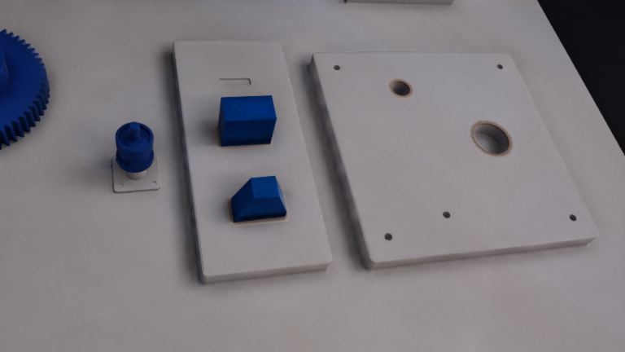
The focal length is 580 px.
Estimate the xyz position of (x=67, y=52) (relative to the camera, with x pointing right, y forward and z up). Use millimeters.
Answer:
(-109, 261, 55)

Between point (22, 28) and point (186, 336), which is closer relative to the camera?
point (186, 336)

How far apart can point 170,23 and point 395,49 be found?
11.6 cm

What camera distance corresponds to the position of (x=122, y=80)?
259 millimetres

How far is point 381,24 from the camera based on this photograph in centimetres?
31.7

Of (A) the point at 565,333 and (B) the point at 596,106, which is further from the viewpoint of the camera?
(B) the point at 596,106

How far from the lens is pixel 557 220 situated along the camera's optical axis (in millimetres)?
260

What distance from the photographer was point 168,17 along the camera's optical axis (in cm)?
28.6

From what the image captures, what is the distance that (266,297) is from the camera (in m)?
0.221

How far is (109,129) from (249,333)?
0.104 meters

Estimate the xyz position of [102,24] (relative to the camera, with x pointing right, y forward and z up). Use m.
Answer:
(-0.099, 0.274, 0.071)

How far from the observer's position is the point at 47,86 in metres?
0.241

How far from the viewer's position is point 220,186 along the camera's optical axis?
0.232m

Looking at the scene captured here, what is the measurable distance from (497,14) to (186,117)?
20.2 cm

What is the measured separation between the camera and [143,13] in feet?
0.930

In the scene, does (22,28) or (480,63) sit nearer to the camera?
(22,28)

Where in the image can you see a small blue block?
[266, 189]

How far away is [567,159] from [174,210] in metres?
0.194
